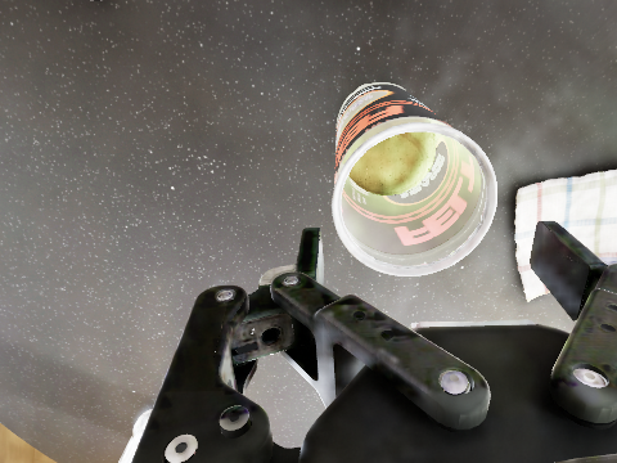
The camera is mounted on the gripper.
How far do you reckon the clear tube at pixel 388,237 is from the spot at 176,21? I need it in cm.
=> 27.1 cm
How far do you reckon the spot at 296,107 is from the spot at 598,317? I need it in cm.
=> 32.8 cm
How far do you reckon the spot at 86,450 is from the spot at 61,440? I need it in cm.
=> 3.9 cm
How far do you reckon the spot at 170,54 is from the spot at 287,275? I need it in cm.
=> 32.0 cm
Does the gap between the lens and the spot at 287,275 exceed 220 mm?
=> no
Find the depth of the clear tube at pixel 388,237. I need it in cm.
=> 23.3 cm
